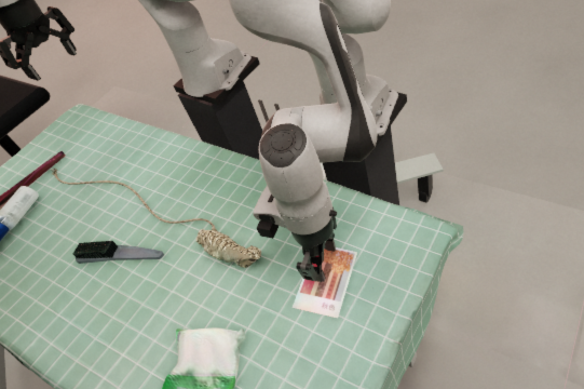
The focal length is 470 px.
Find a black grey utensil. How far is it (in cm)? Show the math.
Position in the image: (87, 251)
Edges: (72, 253), (150, 248)
Apparent size = sqrt((150 - 72)^2 + (253 - 248)^2) = 78 px
Physical size: about 17.0 cm
Depth = focal length * physical size / apparent size = 470 * 17.0 / 78 = 102.4 cm
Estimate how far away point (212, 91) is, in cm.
136.3
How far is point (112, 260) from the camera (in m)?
1.037
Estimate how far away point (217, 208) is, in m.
1.096
